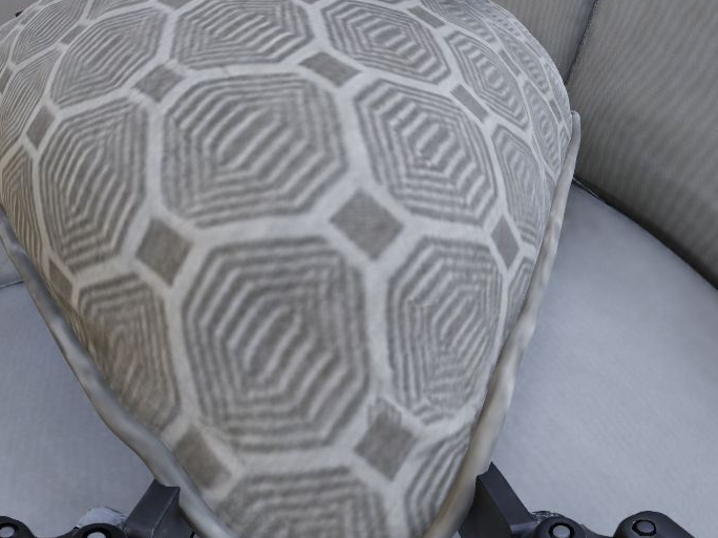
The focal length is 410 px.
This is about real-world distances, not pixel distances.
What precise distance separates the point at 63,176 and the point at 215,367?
0.215ft

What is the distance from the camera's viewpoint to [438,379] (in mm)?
87

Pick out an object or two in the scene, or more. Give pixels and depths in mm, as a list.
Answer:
- patterned beige pillow [174,212]: 81 mm

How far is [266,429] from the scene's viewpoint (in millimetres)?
78

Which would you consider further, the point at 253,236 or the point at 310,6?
the point at 310,6

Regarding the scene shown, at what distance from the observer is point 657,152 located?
28.9 cm

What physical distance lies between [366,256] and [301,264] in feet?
0.044

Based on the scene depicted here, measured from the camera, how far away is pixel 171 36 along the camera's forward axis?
0.319 feet

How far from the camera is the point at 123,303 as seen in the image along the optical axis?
8.4 cm

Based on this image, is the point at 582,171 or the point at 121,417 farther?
the point at 582,171

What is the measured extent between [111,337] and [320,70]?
86mm

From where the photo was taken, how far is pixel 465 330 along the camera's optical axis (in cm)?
9.3

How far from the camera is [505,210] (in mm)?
108

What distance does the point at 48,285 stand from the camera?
9.9cm

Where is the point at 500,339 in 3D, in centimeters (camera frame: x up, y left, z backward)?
(-1.9, -3.9, -10.6)

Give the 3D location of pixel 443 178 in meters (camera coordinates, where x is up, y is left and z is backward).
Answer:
(0.021, -0.020, -0.094)

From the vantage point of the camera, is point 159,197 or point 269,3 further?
point 269,3

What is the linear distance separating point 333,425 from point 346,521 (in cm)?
2.4
